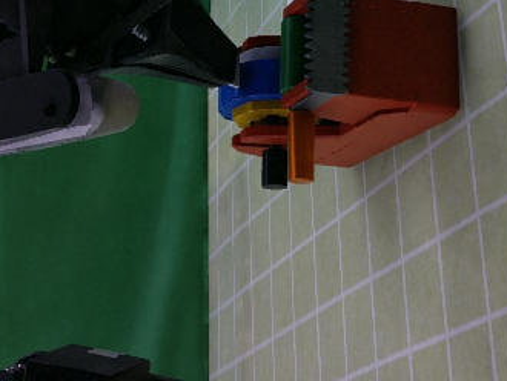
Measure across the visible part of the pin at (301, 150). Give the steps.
True size ≈ 3.7 cm
Edge pixels: (301, 107), (301, 183)
Apparent size = 183 - 107 = 76 px
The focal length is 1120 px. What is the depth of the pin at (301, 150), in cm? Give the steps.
Distance from the camera = focal length · true size / apparent size = 1120 · 3.7 / 76 = 54.5 cm
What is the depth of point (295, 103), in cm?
54.0
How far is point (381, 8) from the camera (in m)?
0.544
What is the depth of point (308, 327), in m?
0.696
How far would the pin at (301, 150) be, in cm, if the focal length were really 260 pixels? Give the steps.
Distance from the camera = focal length · true size / apparent size = 260 · 3.7 / 76 = 12.7 cm
